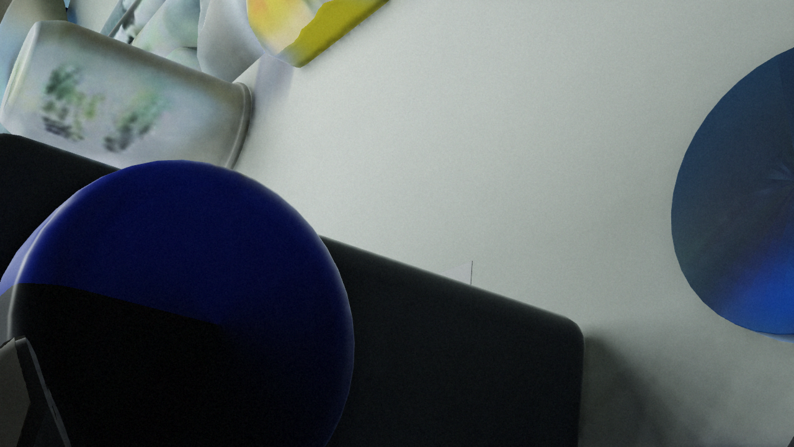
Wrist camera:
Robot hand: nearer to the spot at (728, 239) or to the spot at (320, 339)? The spot at (320, 339)
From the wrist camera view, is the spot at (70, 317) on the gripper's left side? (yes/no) Yes
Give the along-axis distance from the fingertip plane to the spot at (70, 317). Roughly 1.2 centimetres
